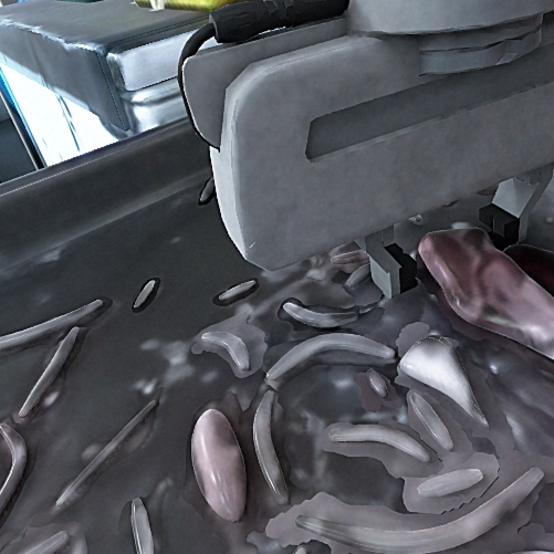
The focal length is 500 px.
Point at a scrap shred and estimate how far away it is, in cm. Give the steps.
Pixel: (45, 387)
Edge pixels: (23, 424), (81, 327)
Apparent span = sqrt((81 - 23)^2 + (424 - 327)^2) = 113 px
True span ≈ 5.3 cm
Distance = focal length * true span / apparent span = 500 * 5.3 / 113 = 23.5 cm
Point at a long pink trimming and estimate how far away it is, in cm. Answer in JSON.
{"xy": [487, 291], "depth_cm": 21.0}
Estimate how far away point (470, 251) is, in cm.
22.9
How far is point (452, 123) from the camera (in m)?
0.187
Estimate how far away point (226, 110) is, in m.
0.162
